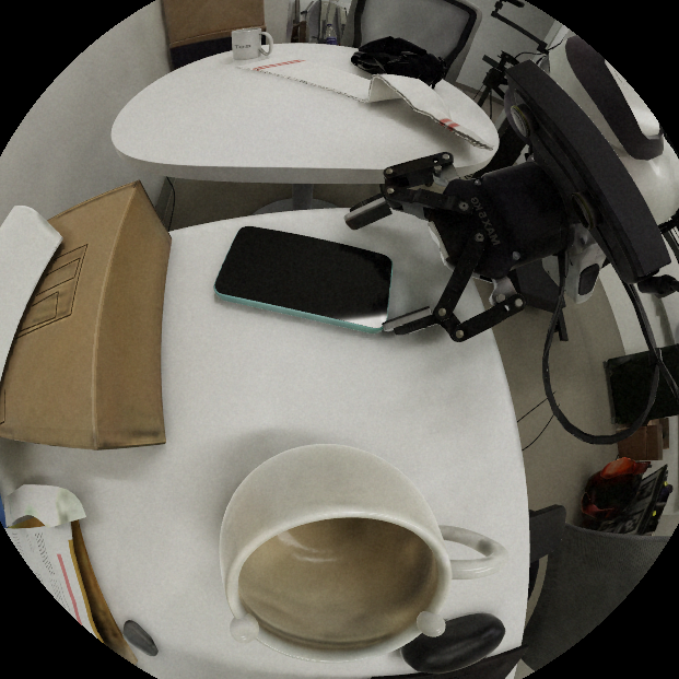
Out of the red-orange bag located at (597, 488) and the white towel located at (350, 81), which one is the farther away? It's the red-orange bag.
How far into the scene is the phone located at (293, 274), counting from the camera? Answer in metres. Somewhere near 0.197 m.
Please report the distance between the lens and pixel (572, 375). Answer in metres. Maybe 1.111 m.
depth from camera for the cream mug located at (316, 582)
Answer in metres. The camera is 0.123 m from the cream mug located at (316, 582).
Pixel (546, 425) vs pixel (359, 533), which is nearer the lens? Pixel (359, 533) is nearer.
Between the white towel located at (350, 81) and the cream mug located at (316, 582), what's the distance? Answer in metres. Approximately 0.723 m.
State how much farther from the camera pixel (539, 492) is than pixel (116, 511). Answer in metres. Pixel (539, 492) is farther by 0.758 m.
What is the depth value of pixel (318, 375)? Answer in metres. Estimated at 0.189 m.
